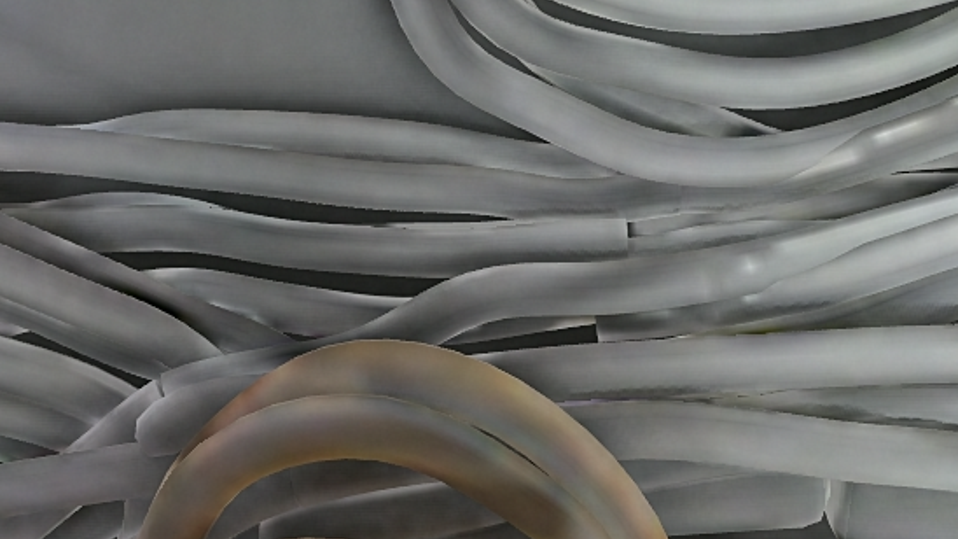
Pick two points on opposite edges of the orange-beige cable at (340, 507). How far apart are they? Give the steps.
Actual size ≈ 2.7 cm
Endpoints: (149, 507), (652, 507)
Size in pixels = 652 - 149 = 503 px
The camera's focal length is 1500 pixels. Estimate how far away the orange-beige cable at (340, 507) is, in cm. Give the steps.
Depth = focal length · actual size / size in pixels = 1500 · 2.7 / 503 = 8.1 cm
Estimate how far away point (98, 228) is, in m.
0.111
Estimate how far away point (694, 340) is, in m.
0.092
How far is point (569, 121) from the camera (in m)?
0.101
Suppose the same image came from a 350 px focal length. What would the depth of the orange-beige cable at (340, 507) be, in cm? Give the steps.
Depth = focal length · actual size / size in pixels = 350 · 2.7 / 503 = 1.9 cm
